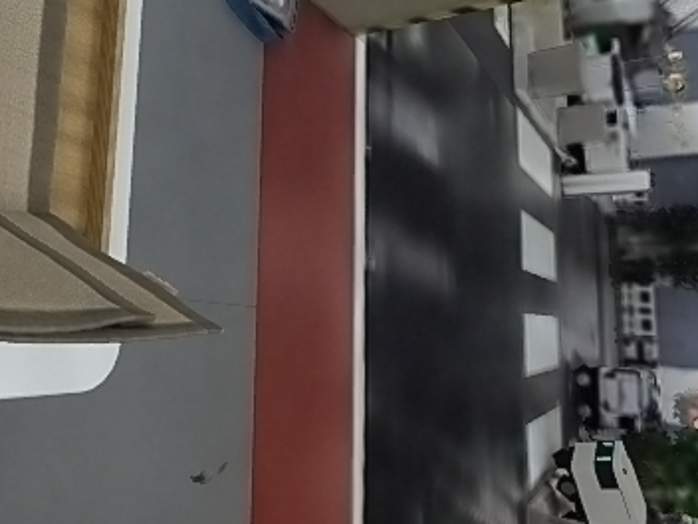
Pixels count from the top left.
Work out how far the wooden tray wall near (x=102, y=229) is from the camera's viewpoint. 1.5 feet
Please tell me the depth of the spot at (x=181, y=439) as seen from the camera. 6.1 feet
Could you estimate how far the spot at (x=143, y=92) is from the camera? 5.6 feet
